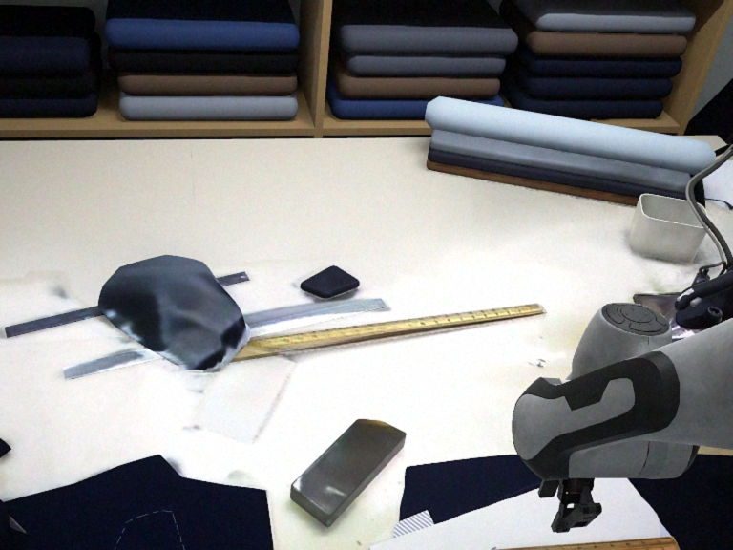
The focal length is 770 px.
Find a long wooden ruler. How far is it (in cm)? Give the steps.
Position in the image: (295, 342)
Edges: (240, 351), (542, 306)
Size in the image = sqrt((542 - 240)**2 + (351 - 306)**2) = 305 px
Real size ~ 59.2 cm
Depth = focal length * real size / size in the image = 770 * 59.2 / 305 = 149.5 cm
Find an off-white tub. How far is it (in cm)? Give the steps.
Position in the image: (680, 226)
Edges: (630, 221), (705, 235)
Size in the image = sqrt((705 - 630)**2 + (235 - 221)**2) = 76 px
Real size ~ 15.8 cm
Depth = focal length * real size / size in the image = 770 * 15.8 / 76 = 160.1 cm
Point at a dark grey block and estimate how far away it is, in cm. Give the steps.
Position in the image: (329, 498)
Edges: (328, 447), (368, 484)
Size in the image = sqrt((368 - 328)**2 + (484 - 447)**2) = 54 px
Real size ~ 8.1 cm
Depth = focal length * real size / size in the image = 770 * 8.1 / 54 = 115.5 cm
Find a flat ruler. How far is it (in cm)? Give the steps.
Position in the image: (282, 327)
Edges: (251, 331), (383, 302)
Size in the image = sqrt((383 - 251)**2 + (331 - 302)**2) = 135 px
Real size ~ 26.4 cm
Depth = focal length * real size / size in the image = 770 * 26.4 / 135 = 150.6 cm
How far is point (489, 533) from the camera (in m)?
1.106
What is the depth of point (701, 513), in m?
1.174
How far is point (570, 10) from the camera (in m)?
2.013
